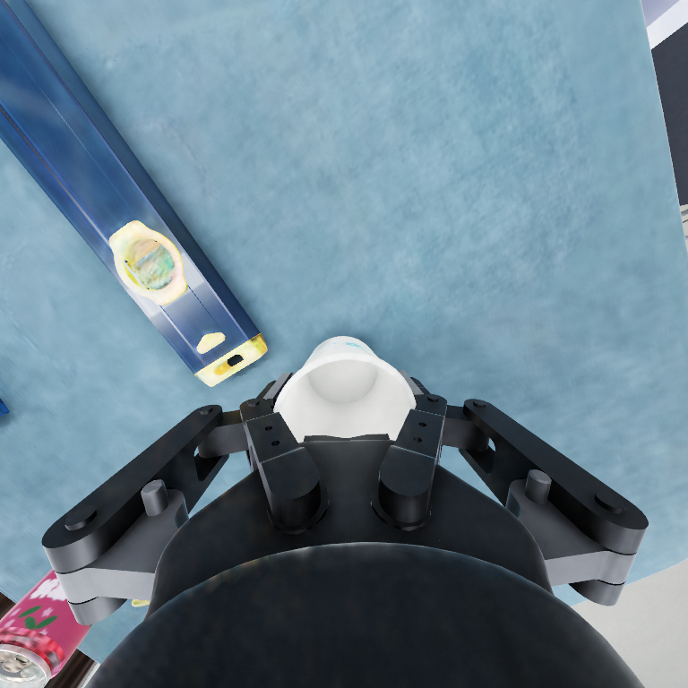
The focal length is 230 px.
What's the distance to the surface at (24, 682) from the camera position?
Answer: 15.4 cm.
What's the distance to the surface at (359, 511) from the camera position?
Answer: 5.6 cm.
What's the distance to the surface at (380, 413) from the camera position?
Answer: 15.3 cm.
